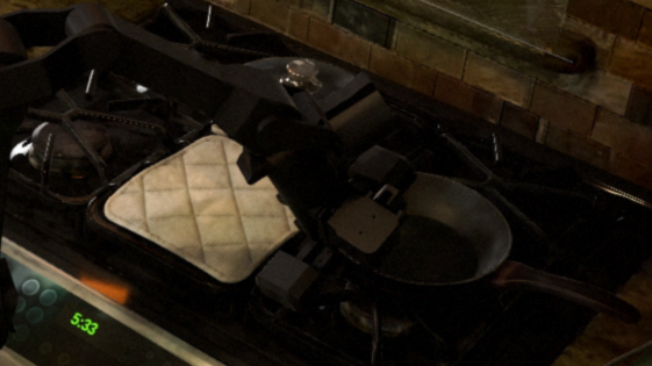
the stovetop at column 545, row 256 depth (from camera):
163cm
greater camera distance (the point at column 317, row 18, the point at column 279, row 121):
The point at column 317, row 18
depth at the point at column 99, row 288:
154cm
how much farther the point at column 348, row 2 is than the point at column 200, row 346:
48cm
camera range to the point at column 373, row 124:
134cm
the point at column 30, row 361 depth (from camera):
151cm
